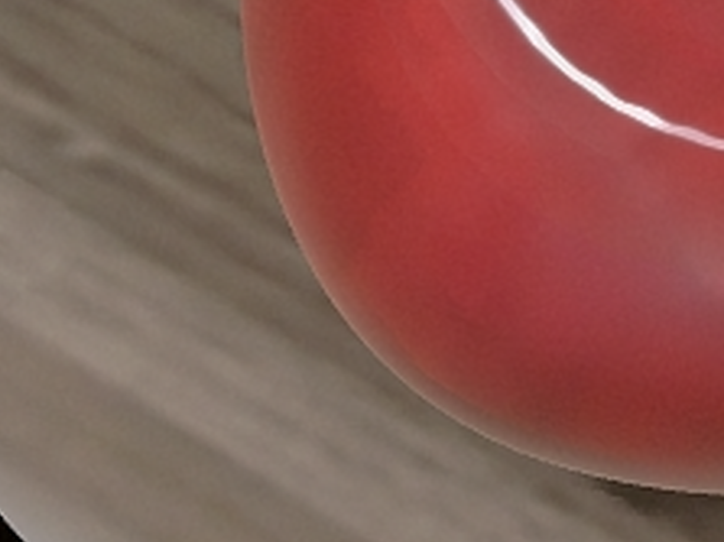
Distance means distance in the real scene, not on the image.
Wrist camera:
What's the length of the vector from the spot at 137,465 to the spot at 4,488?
Around 0.5 in, point to point.
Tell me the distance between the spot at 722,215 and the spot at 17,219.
Best guess: 3.6 in.
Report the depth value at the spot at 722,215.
The spot at 722,215 sits about 5.8 in away.
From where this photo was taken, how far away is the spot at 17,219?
Roughly 8.8 in from the viewpoint.
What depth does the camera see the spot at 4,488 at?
It's 8.6 in away.
